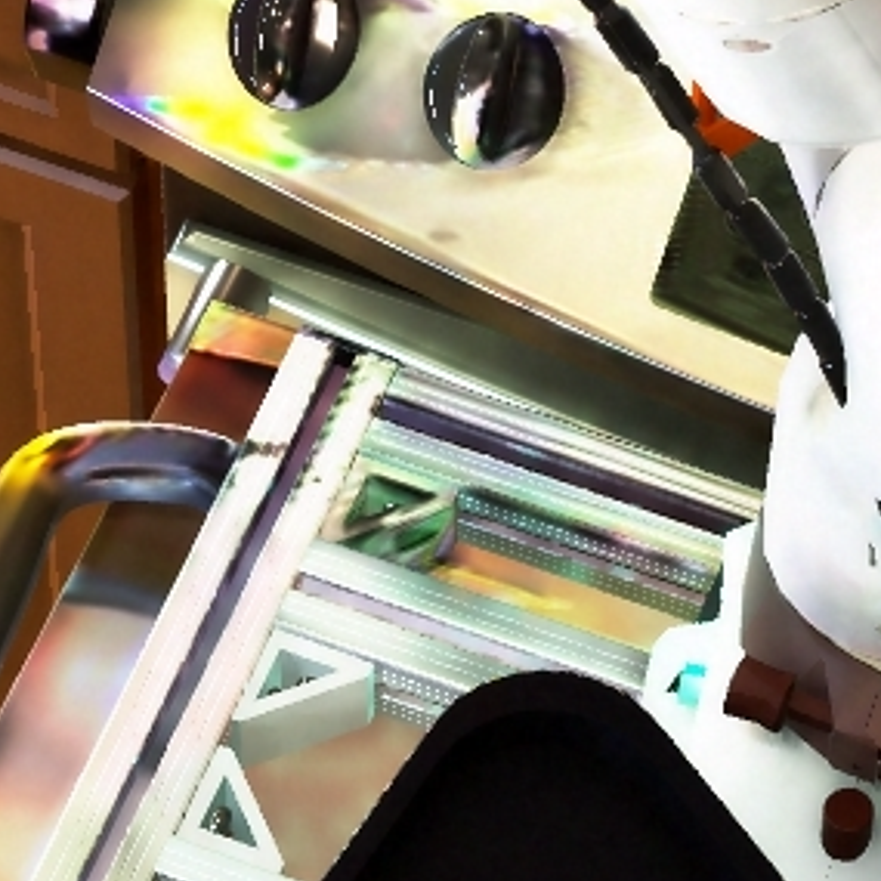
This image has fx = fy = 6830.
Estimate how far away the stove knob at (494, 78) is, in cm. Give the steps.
True size ≈ 5.6 cm
Endpoints: (494, 12), (494, 170)
Size in pixels = 170 - 12 = 158 px
Distance from the camera = focal length × true size / size in pixels = 6830 × 5.6 / 158 = 242.1 cm
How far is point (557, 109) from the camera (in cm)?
236.6
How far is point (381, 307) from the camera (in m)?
2.536
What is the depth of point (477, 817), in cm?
203.8
